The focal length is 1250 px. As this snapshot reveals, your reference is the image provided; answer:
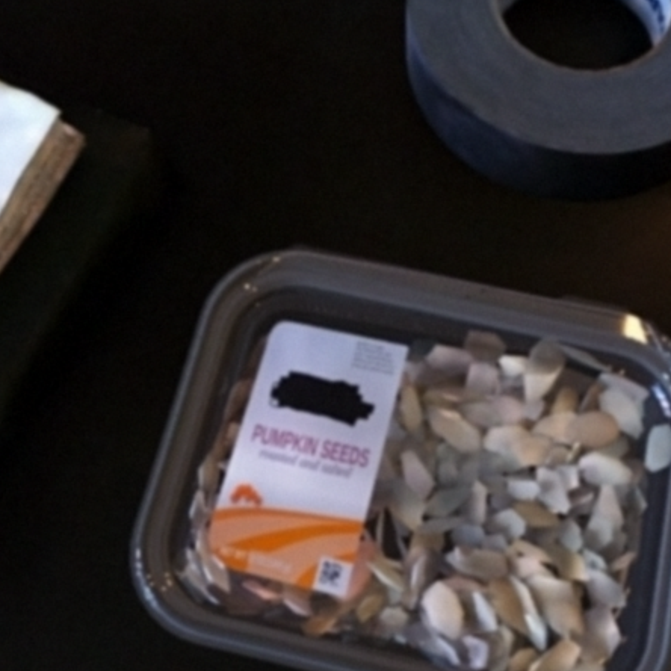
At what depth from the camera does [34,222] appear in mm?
510

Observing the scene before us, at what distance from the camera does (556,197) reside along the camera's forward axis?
21.24 inches

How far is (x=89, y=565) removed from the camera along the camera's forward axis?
1.658 feet

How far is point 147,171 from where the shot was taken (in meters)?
0.528

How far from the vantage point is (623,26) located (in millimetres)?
571

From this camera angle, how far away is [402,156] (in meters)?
0.555

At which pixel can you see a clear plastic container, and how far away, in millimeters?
(443, 284), 463 millimeters

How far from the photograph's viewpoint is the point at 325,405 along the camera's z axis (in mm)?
451

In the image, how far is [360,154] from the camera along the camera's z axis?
557 mm
